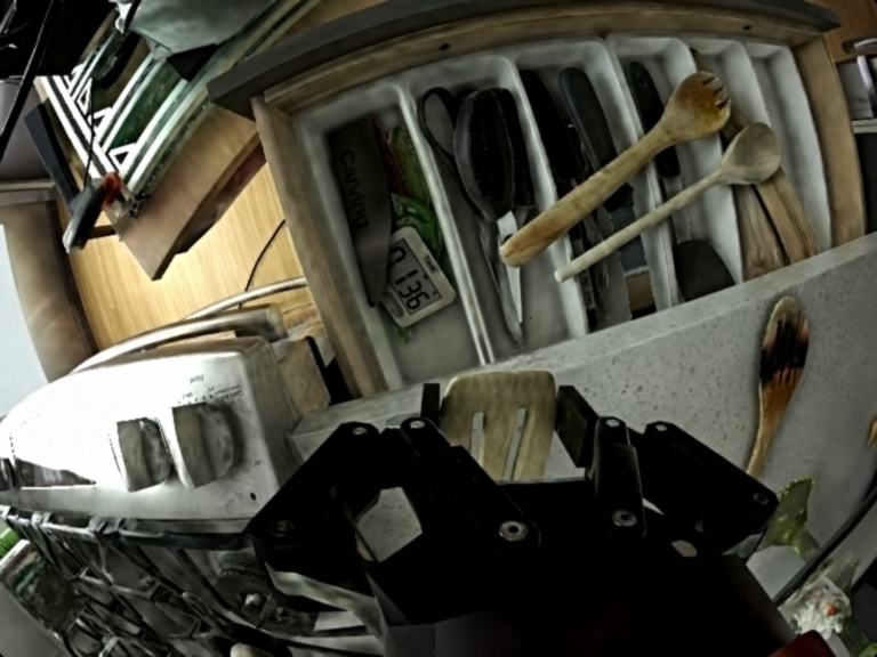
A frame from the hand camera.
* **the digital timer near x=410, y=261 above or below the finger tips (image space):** Above.
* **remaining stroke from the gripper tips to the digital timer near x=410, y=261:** 0.172 meters.
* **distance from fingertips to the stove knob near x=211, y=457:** 0.178 meters.
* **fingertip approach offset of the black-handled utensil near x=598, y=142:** 0.141 meters.
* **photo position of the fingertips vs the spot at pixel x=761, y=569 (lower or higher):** Higher.
